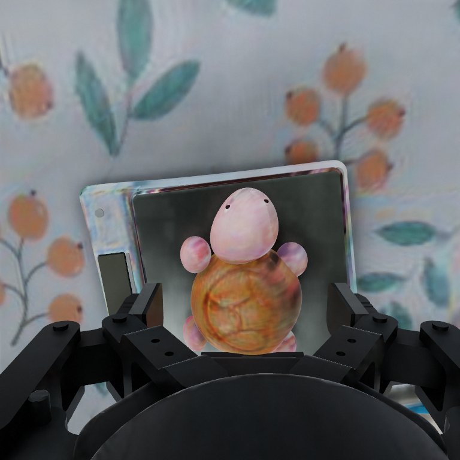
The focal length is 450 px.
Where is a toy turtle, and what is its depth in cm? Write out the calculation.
Pixel: (244, 287)
Opposite edges: (188, 271), (304, 271)
Apparent span = 304 - 188 = 116 px
Real span ≈ 5.2 cm
Distance from the camera = focal length * real span / apparent span = 450 * 5.2 / 116 = 20.2 cm
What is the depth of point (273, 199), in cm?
20.4
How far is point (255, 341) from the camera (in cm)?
19.1
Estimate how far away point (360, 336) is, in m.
0.13
